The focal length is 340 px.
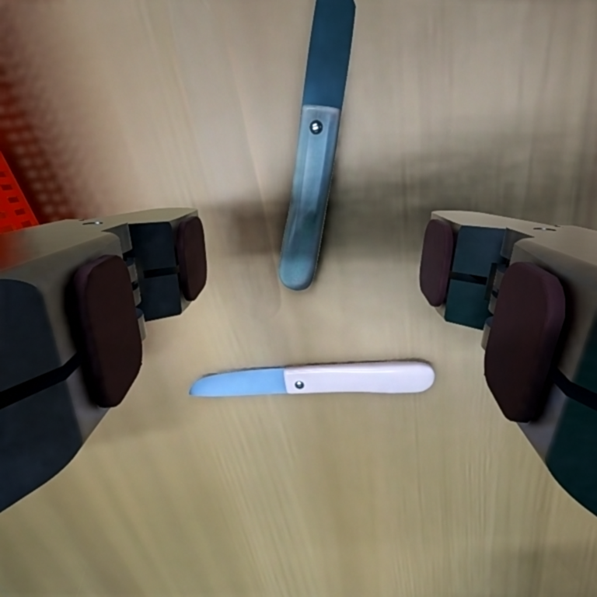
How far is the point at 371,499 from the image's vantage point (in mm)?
282

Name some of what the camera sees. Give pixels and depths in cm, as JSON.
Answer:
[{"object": "pale handled knife", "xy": [225, 385], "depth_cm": 24.1}, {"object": "grey handled knife", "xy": [330, 15], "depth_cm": 16.0}]

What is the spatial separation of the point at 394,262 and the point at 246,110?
0.119 meters

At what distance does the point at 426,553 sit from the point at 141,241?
1.167 ft

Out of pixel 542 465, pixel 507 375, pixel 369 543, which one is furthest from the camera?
pixel 369 543

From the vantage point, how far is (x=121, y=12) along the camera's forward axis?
167 mm

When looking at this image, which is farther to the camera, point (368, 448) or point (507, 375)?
point (368, 448)

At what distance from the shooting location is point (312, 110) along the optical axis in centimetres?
17.0

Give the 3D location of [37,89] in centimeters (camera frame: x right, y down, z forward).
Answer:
(-14.2, -11.4, 18.2)

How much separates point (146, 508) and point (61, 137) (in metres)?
0.306

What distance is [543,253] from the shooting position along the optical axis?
0.210 ft

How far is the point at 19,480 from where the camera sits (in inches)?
2.08

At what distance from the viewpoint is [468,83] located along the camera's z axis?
0.550ft

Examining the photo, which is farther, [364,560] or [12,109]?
[364,560]

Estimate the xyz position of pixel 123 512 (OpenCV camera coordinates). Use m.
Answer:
(-0.162, 0.198, 0.310)

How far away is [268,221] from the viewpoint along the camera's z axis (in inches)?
7.89

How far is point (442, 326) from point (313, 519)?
209mm

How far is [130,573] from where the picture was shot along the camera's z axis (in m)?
0.346
